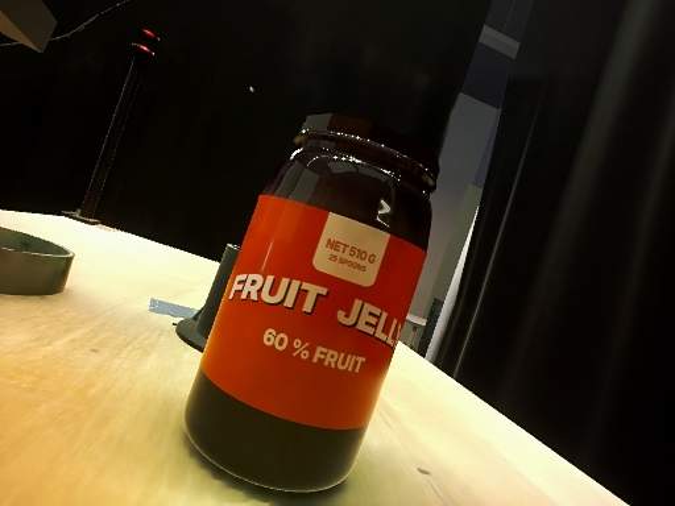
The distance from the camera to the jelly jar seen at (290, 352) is 13 cm.
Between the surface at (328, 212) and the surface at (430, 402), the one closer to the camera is the surface at (328, 212).
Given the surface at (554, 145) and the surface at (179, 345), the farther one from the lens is the surface at (554, 145).
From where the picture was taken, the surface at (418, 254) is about 15 cm away.
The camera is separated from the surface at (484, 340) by 85 cm.
